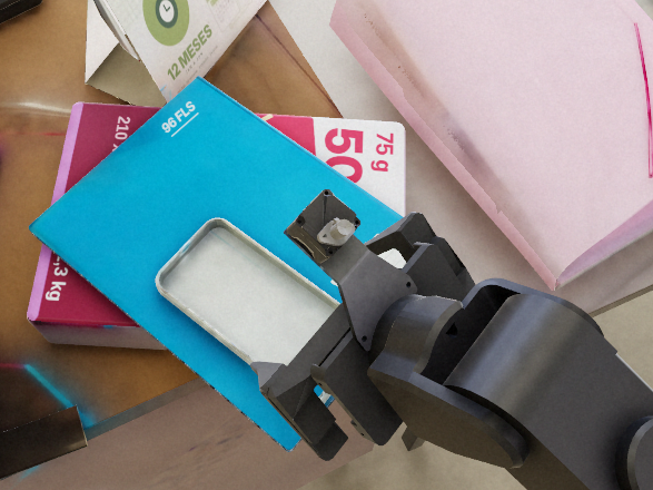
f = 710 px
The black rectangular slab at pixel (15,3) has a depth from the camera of twenty-nine inches.
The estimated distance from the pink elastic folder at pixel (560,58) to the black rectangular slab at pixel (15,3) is twenty-two inches.
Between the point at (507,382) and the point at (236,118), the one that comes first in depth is the point at (507,382).
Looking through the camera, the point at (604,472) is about twelve inches away.
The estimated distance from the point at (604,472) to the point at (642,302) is forty-nine inches.
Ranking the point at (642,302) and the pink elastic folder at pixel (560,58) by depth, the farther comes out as the point at (642,302).
